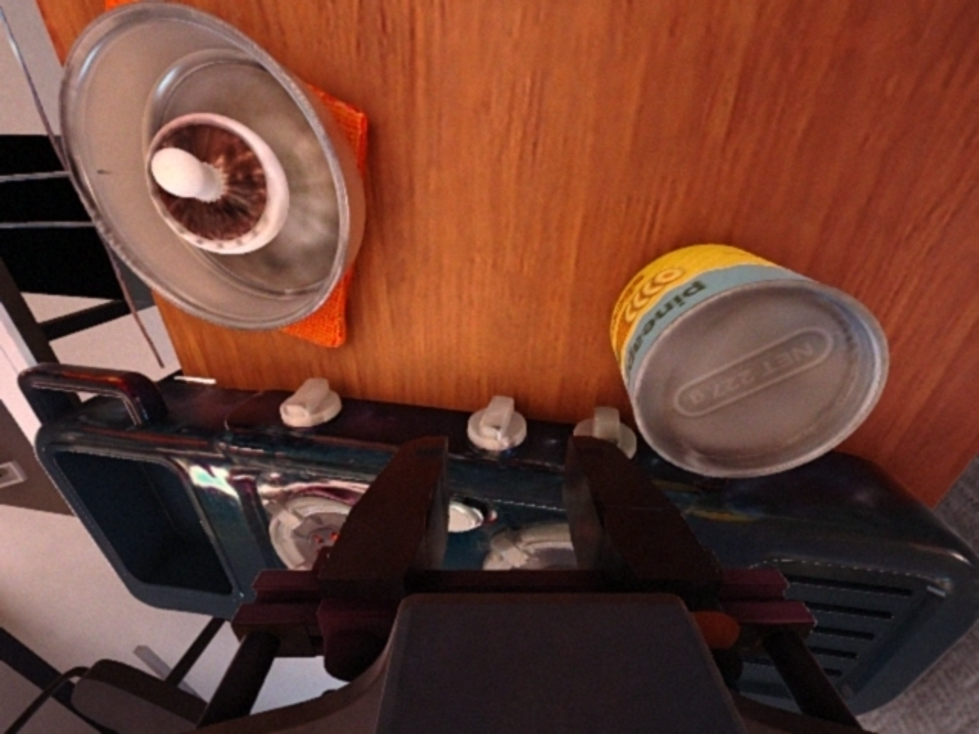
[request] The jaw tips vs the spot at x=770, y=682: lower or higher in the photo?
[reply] higher
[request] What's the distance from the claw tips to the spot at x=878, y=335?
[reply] 103 millimetres
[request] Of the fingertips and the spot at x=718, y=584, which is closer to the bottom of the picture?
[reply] the spot at x=718, y=584
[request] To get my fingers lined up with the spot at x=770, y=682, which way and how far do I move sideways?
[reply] 140 millimetres right
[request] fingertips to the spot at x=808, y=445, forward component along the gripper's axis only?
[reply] 10 millimetres
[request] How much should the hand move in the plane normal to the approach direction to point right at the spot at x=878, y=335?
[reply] 96 millimetres right / 36 millimetres up
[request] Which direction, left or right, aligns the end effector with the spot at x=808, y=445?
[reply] right
